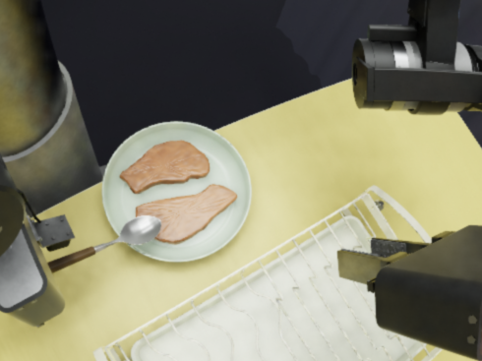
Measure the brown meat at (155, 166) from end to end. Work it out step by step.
Physical size ~ 12.7 cm
Endpoints: (119, 176), (205, 155)
Size in pixels = sqrt((205 - 119)**2 + (176 - 155)**2) = 89 px
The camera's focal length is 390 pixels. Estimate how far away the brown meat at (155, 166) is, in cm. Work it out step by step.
Depth = focal length * physical size / size in pixels = 390 * 12.7 / 89 = 55.7 cm
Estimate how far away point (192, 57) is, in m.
1.50
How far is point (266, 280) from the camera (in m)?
0.52
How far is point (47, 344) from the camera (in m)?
0.43
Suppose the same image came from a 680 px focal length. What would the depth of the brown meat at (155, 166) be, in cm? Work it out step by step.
Depth = focal length * physical size / size in pixels = 680 * 12.7 / 89 = 97.0 cm
